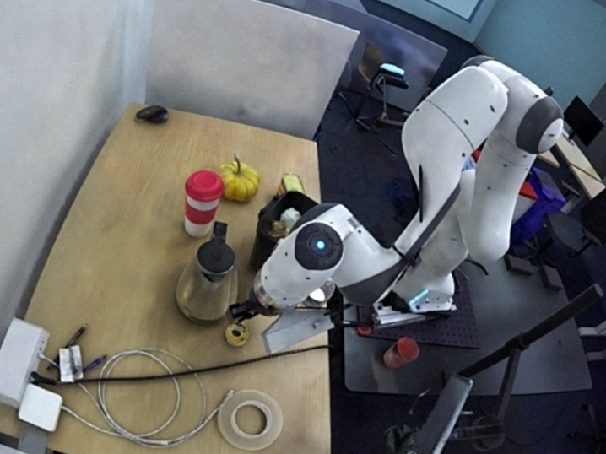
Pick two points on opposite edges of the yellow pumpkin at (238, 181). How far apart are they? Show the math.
Physical size ≈ 13.7 cm
Edges: (221, 165), (253, 196)
Size in pixels = √((253 - 221)² + (196 - 165)²) = 45 px
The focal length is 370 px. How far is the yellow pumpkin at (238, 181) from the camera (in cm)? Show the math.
Distance = focal length × physical size / size in pixels = 370 × 13.7 / 45 = 112.6 cm
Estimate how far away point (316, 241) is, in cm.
49.2
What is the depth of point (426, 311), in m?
0.990
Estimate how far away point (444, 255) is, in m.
0.847
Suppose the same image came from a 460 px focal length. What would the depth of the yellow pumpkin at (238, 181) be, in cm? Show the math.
Distance = focal length × physical size / size in pixels = 460 × 13.7 / 45 = 140.0 cm
